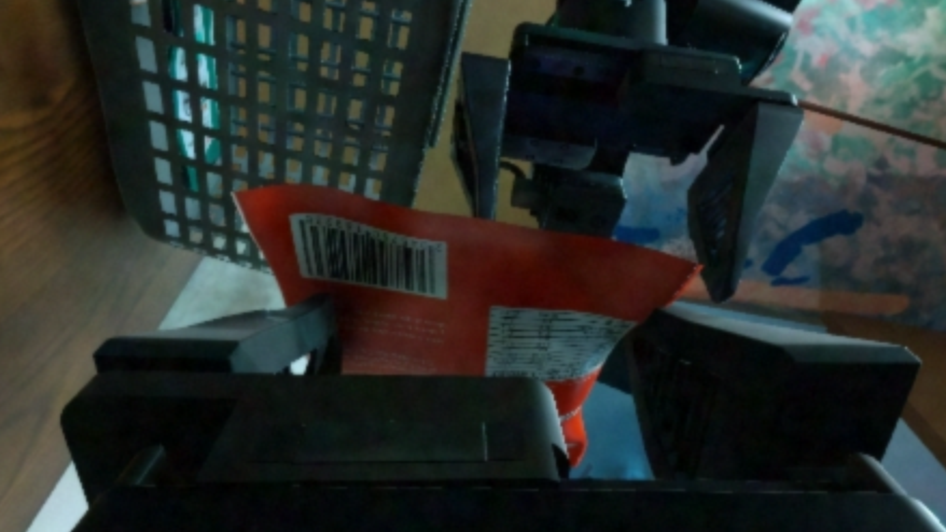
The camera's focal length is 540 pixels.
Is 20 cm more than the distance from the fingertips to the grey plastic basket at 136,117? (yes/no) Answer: No.
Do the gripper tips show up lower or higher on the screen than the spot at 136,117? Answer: Lower.
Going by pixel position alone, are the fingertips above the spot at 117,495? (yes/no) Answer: Yes.
